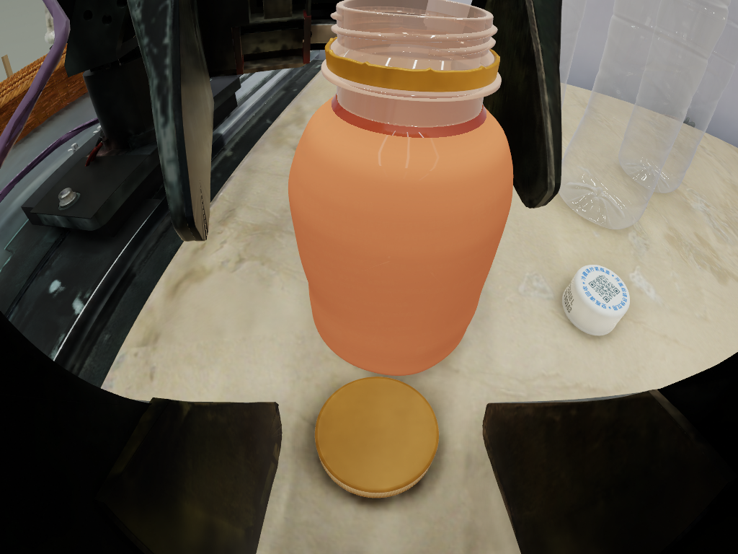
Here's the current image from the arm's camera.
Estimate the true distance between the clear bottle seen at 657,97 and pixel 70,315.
0.304m
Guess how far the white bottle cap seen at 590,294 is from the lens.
0.137m
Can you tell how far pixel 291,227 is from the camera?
0.186m
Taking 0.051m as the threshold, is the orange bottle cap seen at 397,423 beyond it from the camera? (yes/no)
yes
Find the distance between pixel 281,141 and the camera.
0.245m
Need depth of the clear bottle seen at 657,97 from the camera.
0.120m
